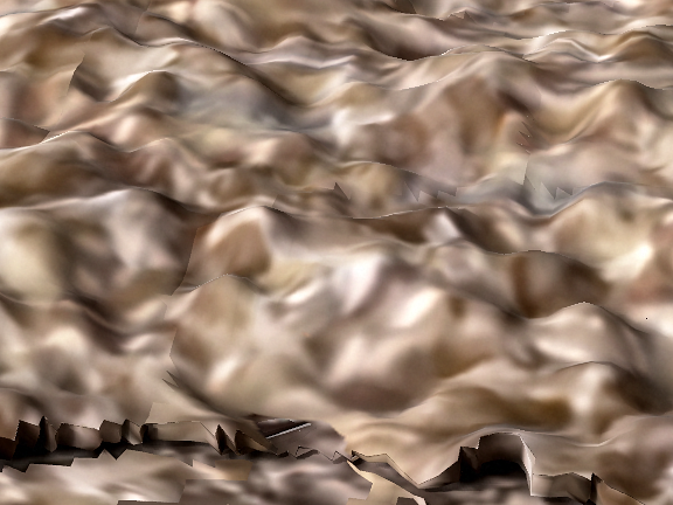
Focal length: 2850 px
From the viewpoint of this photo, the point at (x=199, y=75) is 549 mm away.
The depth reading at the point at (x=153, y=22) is 573 mm.
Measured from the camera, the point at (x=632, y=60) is 550 mm away.
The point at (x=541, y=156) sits 526 mm from the camera.
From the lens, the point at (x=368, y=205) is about 511 mm away.
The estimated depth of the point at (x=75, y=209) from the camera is 495 mm.
